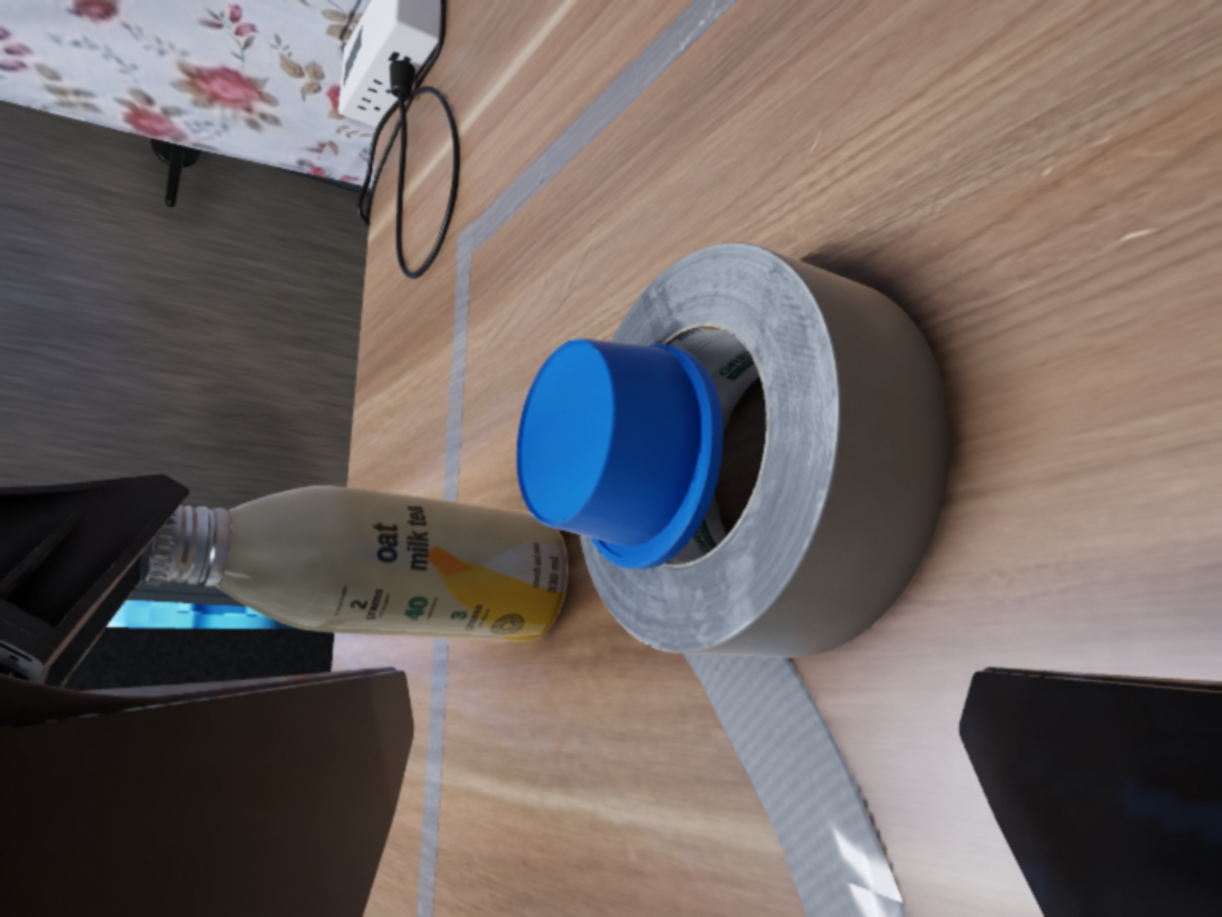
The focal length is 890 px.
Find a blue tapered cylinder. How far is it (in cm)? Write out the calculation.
Pixel: (573, 433)
Opposite edges: (585, 536), (633, 343)
Span in the image = sqrt((633 - 585)^2 + (536 - 343)^2) = 199 px
Real span ≈ 6.4 cm
Depth = focal length * real span / span in the image = 890 * 6.4 / 199 = 28.6 cm
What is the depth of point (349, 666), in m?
0.69
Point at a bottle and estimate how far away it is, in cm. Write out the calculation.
Pixel: (312, 545)
Opposite edges: (231, 546), (566, 588)
Span in the image = sqrt((566 - 231)^2 + (588 - 546)^2) = 338 px
Real span ≈ 15.0 cm
Depth = focal length * real span / span in the image = 890 * 15.0 / 338 = 39.5 cm
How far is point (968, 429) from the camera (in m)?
0.26
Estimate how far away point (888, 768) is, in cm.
26.7
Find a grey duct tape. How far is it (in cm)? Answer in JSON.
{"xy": [775, 323], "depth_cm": 26.5}
